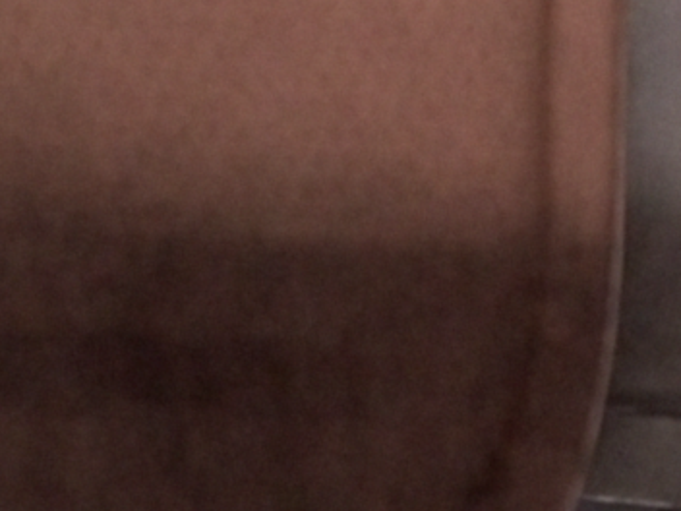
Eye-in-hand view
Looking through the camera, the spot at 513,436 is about 101 mm away.
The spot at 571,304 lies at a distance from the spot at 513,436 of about 12 mm.
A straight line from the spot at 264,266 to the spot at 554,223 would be 26 mm long.
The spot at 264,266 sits 103 mm from the camera.
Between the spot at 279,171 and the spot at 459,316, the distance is 21 mm.
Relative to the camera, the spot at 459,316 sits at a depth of 104 mm.
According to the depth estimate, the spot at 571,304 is 102 mm from the camera.
